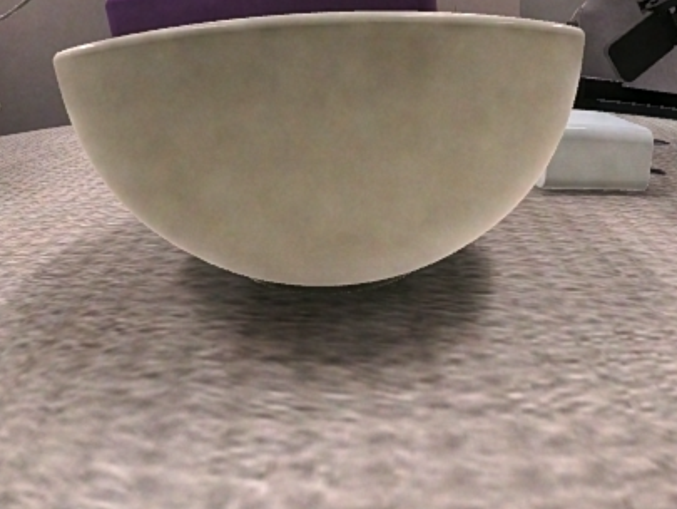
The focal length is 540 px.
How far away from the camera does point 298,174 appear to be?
79mm

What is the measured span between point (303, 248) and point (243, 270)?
20mm

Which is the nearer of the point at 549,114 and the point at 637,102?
the point at 549,114

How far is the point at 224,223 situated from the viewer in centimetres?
8.8

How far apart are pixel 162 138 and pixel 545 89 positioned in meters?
0.062

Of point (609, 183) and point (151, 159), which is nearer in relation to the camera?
point (151, 159)

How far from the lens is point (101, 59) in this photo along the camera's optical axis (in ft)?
0.250

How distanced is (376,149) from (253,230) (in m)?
0.025

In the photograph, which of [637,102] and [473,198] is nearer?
[473,198]

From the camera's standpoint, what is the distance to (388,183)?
0.081m

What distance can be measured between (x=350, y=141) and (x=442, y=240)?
31 millimetres

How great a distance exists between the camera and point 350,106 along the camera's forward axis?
0.237ft

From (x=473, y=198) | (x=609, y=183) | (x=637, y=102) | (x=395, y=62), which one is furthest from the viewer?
(x=637, y=102)

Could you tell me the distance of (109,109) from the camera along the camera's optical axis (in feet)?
0.266

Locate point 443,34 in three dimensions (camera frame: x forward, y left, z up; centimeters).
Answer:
(7.0, -1.5, 3.0)

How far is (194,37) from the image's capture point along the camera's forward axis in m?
0.068

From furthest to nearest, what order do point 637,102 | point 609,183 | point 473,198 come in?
1. point 637,102
2. point 609,183
3. point 473,198

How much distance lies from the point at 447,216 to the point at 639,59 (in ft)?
0.723

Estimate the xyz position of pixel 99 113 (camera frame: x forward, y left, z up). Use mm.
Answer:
(83, 39, 24)

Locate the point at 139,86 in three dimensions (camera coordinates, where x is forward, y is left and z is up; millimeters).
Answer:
(75, 29, 26)

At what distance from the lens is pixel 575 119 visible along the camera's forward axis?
0.658ft

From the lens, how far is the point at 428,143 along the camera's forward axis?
78 mm
